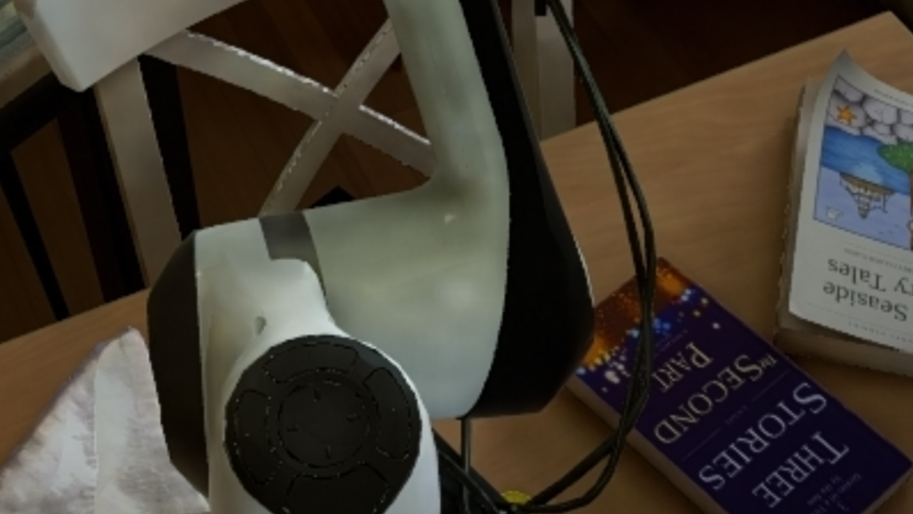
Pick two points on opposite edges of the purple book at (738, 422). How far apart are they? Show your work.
True size ≈ 10.5 cm
Edges: (681, 493), (789, 360)
Size in the image = √((789 - 681)² + (493 - 360)²) = 171 px
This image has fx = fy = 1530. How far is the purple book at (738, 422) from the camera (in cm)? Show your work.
Distance from the camera = focal length · true size / size in the image = 1530 · 10.5 / 171 = 93.9 cm
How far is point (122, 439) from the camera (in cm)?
93.8
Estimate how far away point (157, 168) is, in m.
1.091
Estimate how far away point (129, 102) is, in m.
1.051
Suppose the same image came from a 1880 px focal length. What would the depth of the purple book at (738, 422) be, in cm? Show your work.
Distance from the camera = focal length · true size / size in the image = 1880 · 10.5 / 171 = 115.4 cm
